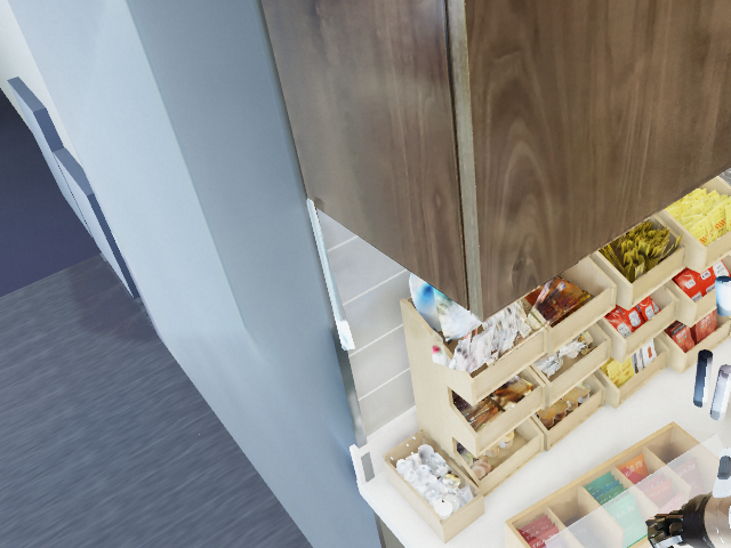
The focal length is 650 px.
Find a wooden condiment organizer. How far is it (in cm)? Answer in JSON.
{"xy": [431, 373], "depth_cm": 108.6}
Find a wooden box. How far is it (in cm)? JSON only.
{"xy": [468, 509], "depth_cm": 111.1}
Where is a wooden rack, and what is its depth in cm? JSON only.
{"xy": [672, 264], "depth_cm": 116.2}
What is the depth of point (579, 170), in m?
0.633
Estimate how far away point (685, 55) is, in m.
0.651
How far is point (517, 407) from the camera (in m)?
1.107
